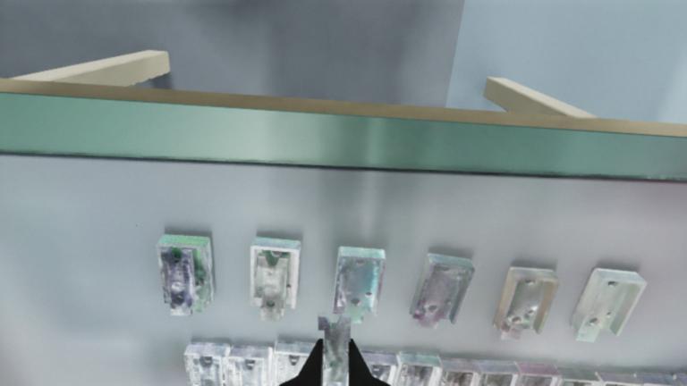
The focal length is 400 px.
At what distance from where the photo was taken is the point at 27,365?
18.9 cm

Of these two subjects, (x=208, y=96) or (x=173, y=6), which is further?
(x=173, y=6)

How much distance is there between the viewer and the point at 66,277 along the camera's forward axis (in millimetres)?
168

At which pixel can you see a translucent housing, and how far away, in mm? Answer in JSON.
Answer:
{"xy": [348, 281], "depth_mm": 166}

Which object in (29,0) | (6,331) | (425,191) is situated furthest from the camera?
(29,0)

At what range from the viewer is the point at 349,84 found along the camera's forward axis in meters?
0.822

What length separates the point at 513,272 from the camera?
16.2 centimetres

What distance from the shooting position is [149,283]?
0.170 m

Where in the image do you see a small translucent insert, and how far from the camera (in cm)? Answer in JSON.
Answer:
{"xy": [338, 337], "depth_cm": 14.5}

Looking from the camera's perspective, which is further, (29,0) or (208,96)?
(29,0)

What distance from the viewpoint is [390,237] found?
0.160 m

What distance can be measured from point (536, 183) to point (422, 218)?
0.044 m

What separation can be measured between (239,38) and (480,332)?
2.481ft

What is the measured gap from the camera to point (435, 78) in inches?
32.16

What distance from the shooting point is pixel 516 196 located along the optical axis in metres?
0.153

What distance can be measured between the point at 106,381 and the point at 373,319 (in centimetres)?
13.4

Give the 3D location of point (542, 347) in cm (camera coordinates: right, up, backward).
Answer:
(9.2, -7.2, -18.5)

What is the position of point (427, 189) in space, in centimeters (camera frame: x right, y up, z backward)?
(3.2, 0.1, -15.1)

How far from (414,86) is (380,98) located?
0.074m
